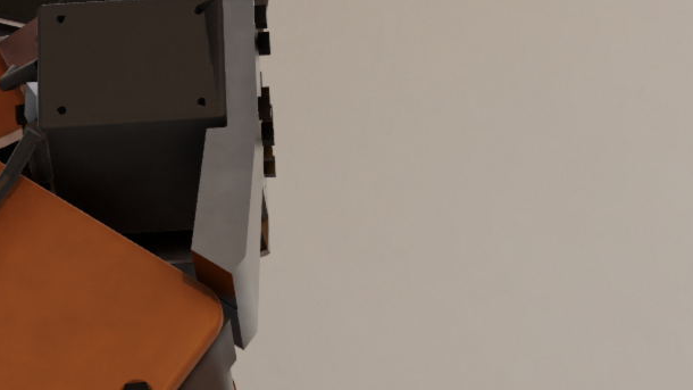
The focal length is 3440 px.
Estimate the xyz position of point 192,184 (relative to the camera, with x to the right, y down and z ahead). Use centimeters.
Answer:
(-2.6, -0.2, 58.1)

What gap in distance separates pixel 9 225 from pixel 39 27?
3.3 centimetres

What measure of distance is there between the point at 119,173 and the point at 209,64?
0.085 ft

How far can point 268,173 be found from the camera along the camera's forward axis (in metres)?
0.593

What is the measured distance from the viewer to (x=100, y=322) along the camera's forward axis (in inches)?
21.91

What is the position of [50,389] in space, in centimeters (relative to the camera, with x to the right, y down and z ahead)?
(-4.7, 3.1, 55.1)

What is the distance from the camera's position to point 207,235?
1.810 ft

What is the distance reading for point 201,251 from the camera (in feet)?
1.805

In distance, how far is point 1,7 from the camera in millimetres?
1049

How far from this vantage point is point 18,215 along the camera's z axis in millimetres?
566

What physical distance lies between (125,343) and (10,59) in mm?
255

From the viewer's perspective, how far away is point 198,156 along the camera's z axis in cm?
57.2

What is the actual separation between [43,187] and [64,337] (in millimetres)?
41

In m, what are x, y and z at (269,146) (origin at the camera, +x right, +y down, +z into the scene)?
(-0.013, -0.008, 0.584)

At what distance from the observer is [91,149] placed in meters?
0.568

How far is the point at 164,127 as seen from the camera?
0.563 meters

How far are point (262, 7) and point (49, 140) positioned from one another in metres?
0.042
